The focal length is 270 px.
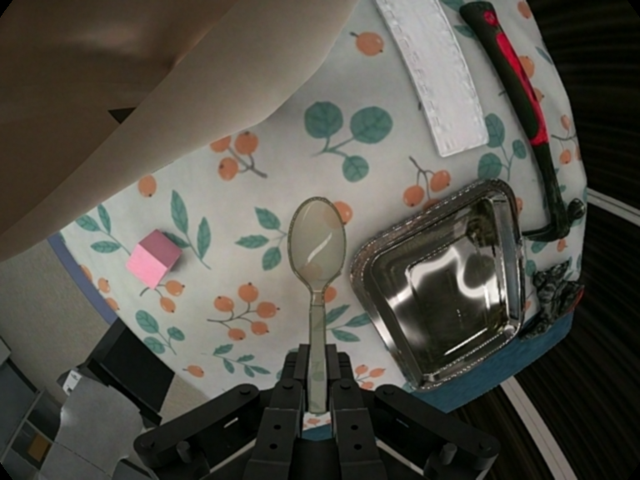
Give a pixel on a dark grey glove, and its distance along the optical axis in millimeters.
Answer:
[552, 298], 280 millimeters

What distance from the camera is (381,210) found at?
0.23 metres

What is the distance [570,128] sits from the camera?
0.650 feet

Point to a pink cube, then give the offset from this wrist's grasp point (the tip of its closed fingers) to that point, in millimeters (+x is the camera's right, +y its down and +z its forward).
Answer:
[162,254], offset (-137, -58, 66)

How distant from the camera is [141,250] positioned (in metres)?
0.19

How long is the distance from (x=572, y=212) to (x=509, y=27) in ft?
0.74

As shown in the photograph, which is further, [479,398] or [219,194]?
[479,398]

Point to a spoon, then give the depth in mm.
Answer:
(322,252), 149 mm

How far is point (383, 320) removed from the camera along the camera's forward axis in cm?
26.1

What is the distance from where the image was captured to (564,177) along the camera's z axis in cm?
22.2

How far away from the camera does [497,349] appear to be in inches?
11.97

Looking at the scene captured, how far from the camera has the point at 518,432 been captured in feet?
1.97

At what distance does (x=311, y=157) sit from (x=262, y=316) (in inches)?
6.53

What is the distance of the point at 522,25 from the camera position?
15.8cm

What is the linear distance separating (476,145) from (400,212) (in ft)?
0.32

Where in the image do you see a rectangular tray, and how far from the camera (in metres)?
(472, 255), 0.256 metres

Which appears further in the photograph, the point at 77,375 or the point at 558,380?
the point at 558,380

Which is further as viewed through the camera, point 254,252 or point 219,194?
point 254,252

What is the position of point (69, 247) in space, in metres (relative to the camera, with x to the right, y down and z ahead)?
(-0.302, 0.010, 0.224)

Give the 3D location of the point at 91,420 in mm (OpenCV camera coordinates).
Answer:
(-352, 277, 237)
